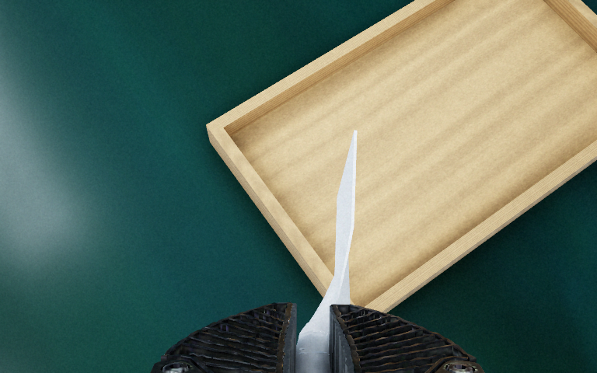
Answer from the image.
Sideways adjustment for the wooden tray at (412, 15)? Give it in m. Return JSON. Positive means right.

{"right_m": 0.076}

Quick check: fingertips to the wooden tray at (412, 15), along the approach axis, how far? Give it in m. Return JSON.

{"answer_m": 0.306}

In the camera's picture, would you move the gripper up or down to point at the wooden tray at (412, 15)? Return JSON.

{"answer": "up"}

